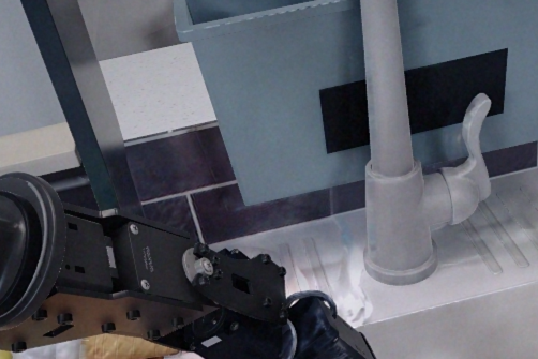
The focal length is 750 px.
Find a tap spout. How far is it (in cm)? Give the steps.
Location: (382, 80)
Opposite edges: (366, 89), (405, 86)
Size in pixels = √((405 - 366)² + (89 - 86)²) = 39 px
Real size ≈ 2.1 cm
Distance = focal length × real size / size in pixels = 750 × 2.1 / 39 = 40.4 cm
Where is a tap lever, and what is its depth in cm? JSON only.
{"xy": [469, 174], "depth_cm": 46.3}
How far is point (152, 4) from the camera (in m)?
0.44
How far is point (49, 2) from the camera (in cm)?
35.2
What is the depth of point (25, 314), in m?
0.22
